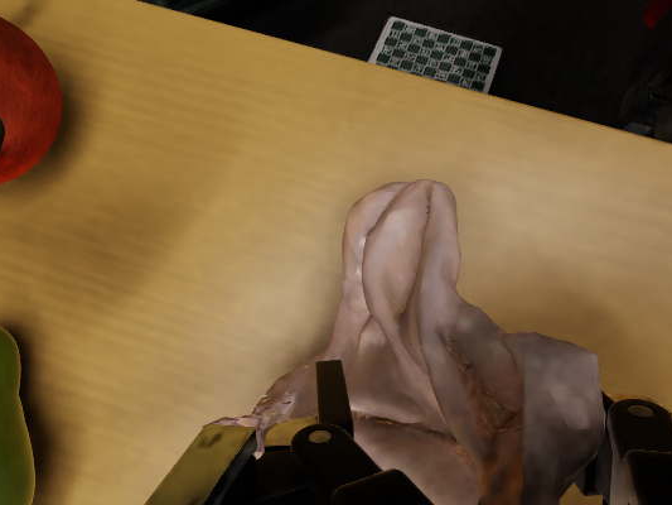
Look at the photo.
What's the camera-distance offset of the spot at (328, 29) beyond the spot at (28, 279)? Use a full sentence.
The distance from the camera to the spot at (328, 29) minus the distance to the spot at (28, 279) comes out to 30.6 inches.
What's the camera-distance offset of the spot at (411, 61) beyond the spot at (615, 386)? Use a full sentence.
The distance from the camera to the spot at (411, 61) minus the distance to the spot at (615, 386) comes out to 27.7 inches.
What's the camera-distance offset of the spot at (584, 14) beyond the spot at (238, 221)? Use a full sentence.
The distance from the camera to the spot at (584, 14) minus the distance to the spot at (238, 221) comes out to 29.4 inches.
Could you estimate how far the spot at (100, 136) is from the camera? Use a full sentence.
The distance between the camera and the spot at (100, 136) comes out to 10.9 inches.
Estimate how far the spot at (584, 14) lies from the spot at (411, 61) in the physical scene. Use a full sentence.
Measured point to point, the spot at (411, 61) and the spot at (584, 14) are 12.4 inches apart.
